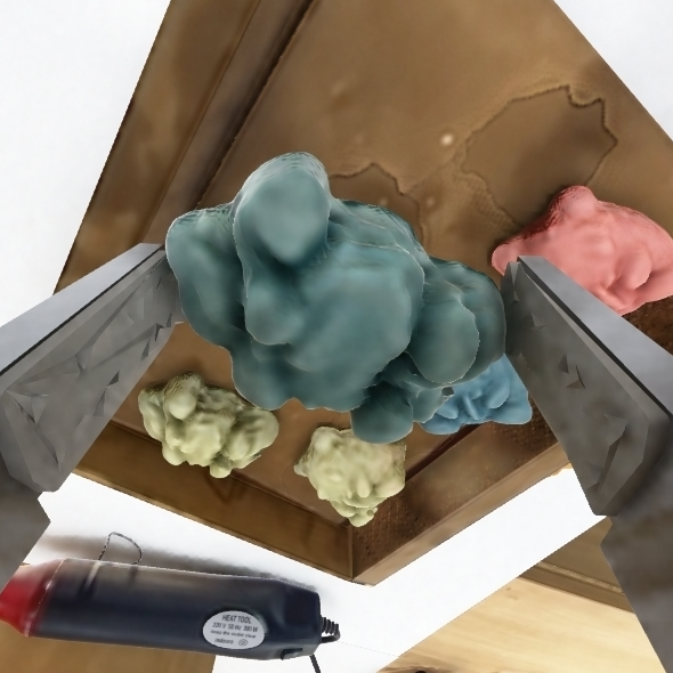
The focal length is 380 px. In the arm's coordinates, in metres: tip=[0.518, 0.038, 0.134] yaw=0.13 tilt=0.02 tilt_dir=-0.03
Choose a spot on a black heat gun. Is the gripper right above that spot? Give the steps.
Black heat gun: pixel (98, 609)
Spot straight below the gripper: (342, 204)
Error right in the image ~ -0.151 m
Error up in the image ~ -0.262 m
Image right, in the arm's axes = (cos(yaw), sin(yaw)) = (cos(0.13), sin(0.13)) = (0.992, 0.130)
Image up, in the arm's axes = (-sin(yaw), cos(yaw)) = (-0.130, 0.992)
Move = error right * image right + error up * image up = -0.151 * (0.992, 0.130) + (-0.262) * (-0.130, 0.992) = (-0.116, -0.280) m
Goal = tip + move = (0.518, 0.038) + (-0.116, -0.280) = (0.402, -0.242) m
Distance to move = sqrt((-0.116)**2 + (-0.280)**2) = 0.303 m
Lined up (within 0.02 m)? 0.303 >= 0.02, so no
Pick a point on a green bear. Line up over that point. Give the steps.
Green bear: pixel (211, 416)
Spot straight below the gripper: (342, 204)
Error right in the image ~ -0.050 m
Error up in the image ~ -0.082 m
Image right, in the arm's axes = (cos(yaw), sin(yaw)) = (cos(0.13), sin(0.13)) = (0.992, 0.130)
Image up, in the arm's axes = (-sin(yaw), cos(yaw)) = (-0.130, 0.992)
Move = error right * image right + error up * image up = -0.050 * (0.992, 0.130) + (-0.082) * (-0.130, 0.992) = (-0.039, -0.088) m
Goal = tip + move = (0.518, 0.038) + (-0.039, -0.088) = (0.479, -0.050) m
Distance to move = sqrt((-0.039)**2 + (-0.088)**2) = 0.096 m
Lined up to begin with (within 0.02 m)? 0.096 >= 0.02, so no
